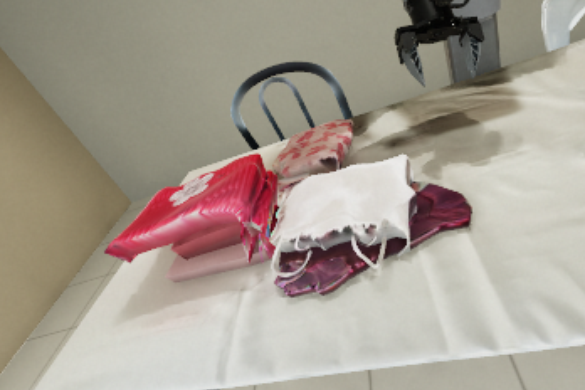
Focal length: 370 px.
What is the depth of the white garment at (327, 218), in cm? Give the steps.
True size: about 23.9 cm
Endpoints: (275, 224), (416, 208)
Apparent size = sqrt((416 - 275)^2 + (224 - 208)^2) = 142 px
Distance from the camera = focal length * true size / apparent size = 370 * 23.9 / 142 = 62.3 cm
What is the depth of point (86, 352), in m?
0.66
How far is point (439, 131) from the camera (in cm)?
79.3
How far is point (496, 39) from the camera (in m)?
0.91
